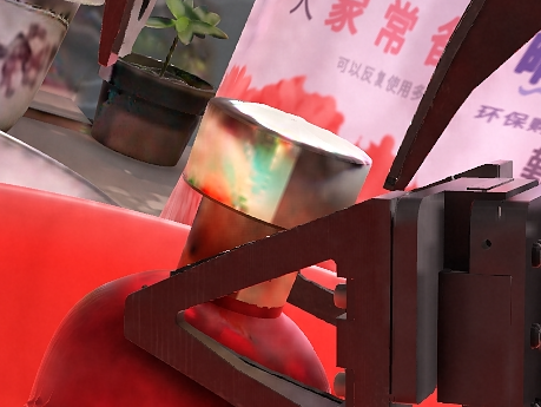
- Distance from the small dark pot at column 131, row 119 to the spot at pixel column 129, row 43, in cm?
- About 108.7 cm
- Tell me how far it is between the spot at pixel column 165, row 389 and the spot at pixel column 211, row 289. (in cm)
- About 3.0 cm
- how far is the spot at pixel column 270, row 136 from the spot at pixel column 164, row 186 in real life
(in cm)
- About 105.8 cm
- Measure the spot at pixel column 501, row 341 to the spot at pixel column 111, row 393, straight line. (in cm)
- About 10.1 cm
- which one closer to camera, the small dark pot at column 131, row 119 or the spot at pixel column 165, row 389?
- The spot at pixel column 165, row 389
